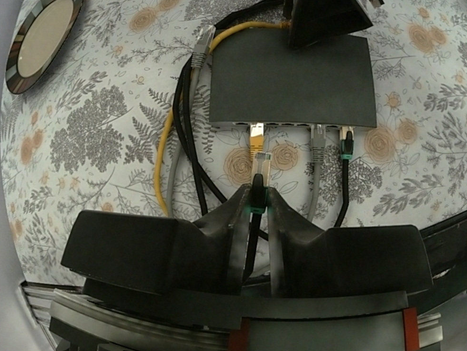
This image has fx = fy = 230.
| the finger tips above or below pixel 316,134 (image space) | below |
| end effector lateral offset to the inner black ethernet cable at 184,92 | left: 7.1 cm |
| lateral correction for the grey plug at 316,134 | right |
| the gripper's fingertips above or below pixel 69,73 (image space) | below |
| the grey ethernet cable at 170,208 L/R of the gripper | left |
